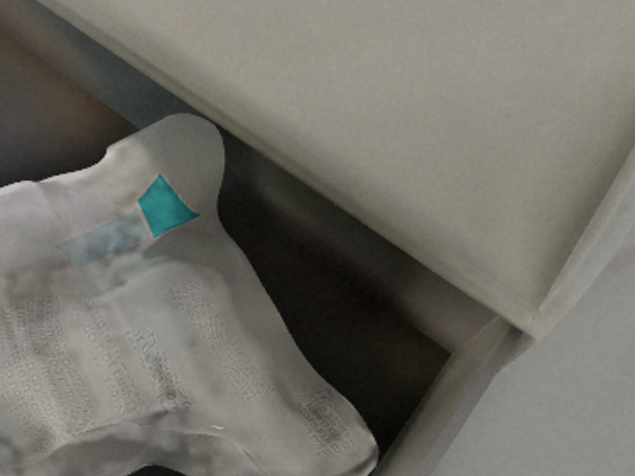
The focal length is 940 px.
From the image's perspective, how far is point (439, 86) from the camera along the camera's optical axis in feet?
0.616

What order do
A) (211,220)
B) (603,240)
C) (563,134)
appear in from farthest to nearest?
(211,220) > (563,134) > (603,240)

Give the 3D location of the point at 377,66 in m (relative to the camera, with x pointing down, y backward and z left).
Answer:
(-0.034, -0.186, -0.012)

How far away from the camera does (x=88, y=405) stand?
175 mm

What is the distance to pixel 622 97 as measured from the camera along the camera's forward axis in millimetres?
197

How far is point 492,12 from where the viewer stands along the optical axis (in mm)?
199

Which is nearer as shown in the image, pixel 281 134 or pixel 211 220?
pixel 281 134

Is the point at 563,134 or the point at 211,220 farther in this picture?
the point at 211,220

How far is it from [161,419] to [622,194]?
0.093 metres

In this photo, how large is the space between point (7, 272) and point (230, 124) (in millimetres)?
58

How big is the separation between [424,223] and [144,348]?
6.0 centimetres

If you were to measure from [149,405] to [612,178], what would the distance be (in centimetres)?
10.0

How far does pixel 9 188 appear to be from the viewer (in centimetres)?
20.1

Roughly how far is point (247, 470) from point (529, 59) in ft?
0.332

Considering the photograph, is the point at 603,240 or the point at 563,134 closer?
the point at 603,240

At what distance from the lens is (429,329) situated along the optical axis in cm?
22.3

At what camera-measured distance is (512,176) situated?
0.182 m

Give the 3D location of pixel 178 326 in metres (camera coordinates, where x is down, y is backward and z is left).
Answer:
(0.018, -0.190, 0.028)

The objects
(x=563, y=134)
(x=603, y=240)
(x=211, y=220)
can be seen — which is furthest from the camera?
(x=211, y=220)

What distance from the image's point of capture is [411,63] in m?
0.189

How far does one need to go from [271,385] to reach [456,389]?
39 mm

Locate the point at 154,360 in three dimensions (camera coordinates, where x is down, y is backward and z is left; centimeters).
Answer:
(2.4, -18.4, 3.2)

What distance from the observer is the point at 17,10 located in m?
0.223
